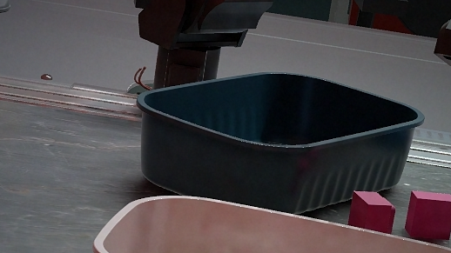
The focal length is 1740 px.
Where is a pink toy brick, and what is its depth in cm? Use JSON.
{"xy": [423, 213], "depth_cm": 134.3}
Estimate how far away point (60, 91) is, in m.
1.616
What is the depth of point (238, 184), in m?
1.308
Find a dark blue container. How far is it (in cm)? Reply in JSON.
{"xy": [356, 136], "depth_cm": 135.0}
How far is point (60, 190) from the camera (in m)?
1.332
